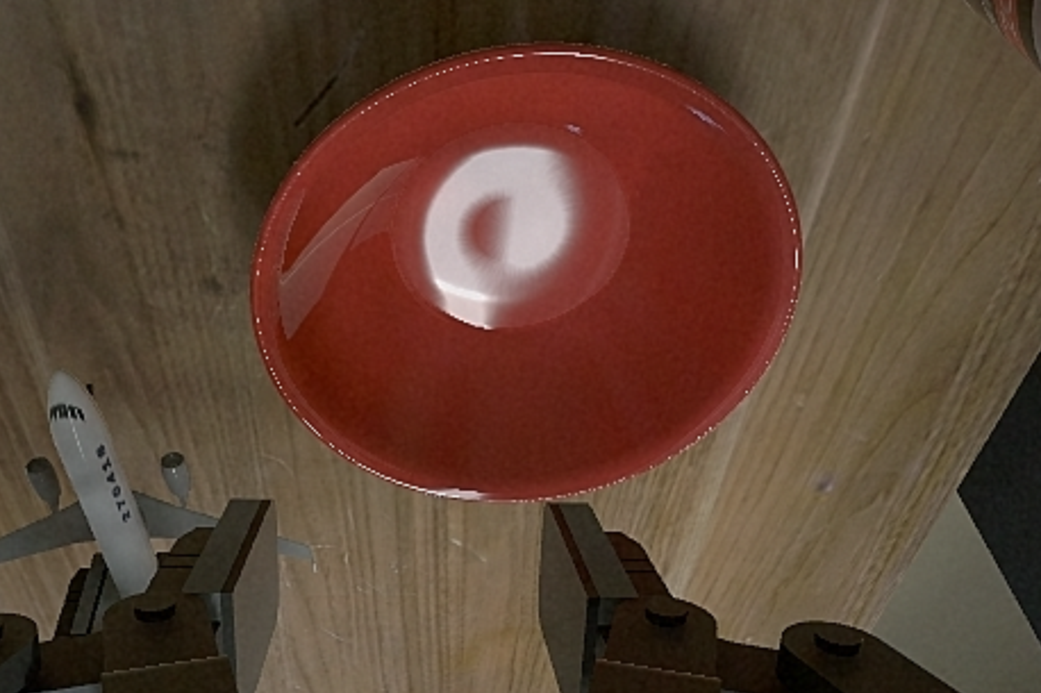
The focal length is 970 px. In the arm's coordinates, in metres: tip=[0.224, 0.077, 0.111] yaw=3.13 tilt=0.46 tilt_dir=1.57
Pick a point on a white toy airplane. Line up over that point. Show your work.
White toy airplane: pixel (94, 507)
Spot straight below the gripper: (407, 117)
Offset right in the image ≈ -0.097 m
Offset up in the image ≈ -0.100 m
Image right, in the arm's axes = (cos(yaw), sin(yaw)) = (cos(3.13), sin(3.13)) = (-1.000, 0.012)
Image up, in the arm's axes = (-sin(yaw), cos(yaw)) = (-0.012, -1.000)
Move = offset right × image right + offset up × image up = -0.097 × (-1.000, 0.012) + (-0.100) × (-0.012, -1.000) = (0.098, 0.099) m
New position = tip + move = (0.224, 0.077) + (0.098, 0.099) = (0.322, 0.176) m
Length of the move = √(0.098² + 0.099²) = 0.139 m
Already lined up (within 0.02 m)? 0.139 ≥ 0.02, so no
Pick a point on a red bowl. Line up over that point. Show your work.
Red bowl: pixel (539, 260)
Spot straight below the gripper: (407, 117)
Offset right in the image ≈ 0.047 m
Offset up in the image ≈ -0.066 m
Image right, in the arm's axes = (cos(yaw), sin(yaw)) = (cos(3.13), sin(3.13)) = (-1.000, 0.012)
Image up, in the arm's axes = (-sin(yaw), cos(yaw)) = (-0.012, -1.000)
Move = offset right × image right + offset up × image up = 0.047 × (-1.000, 0.012) + (-0.066) × (-0.012, -1.000) = (-0.046, 0.067) m
New position = tip + move = (0.224, 0.077) + (-0.046, 0.067) = (0.178, 0.144) m
Length of the move = √((-0.046)² + 0.067²) = 0.081 m
Already lined up (within 0.02 m)? 0.081 ≥ 0.02, so no
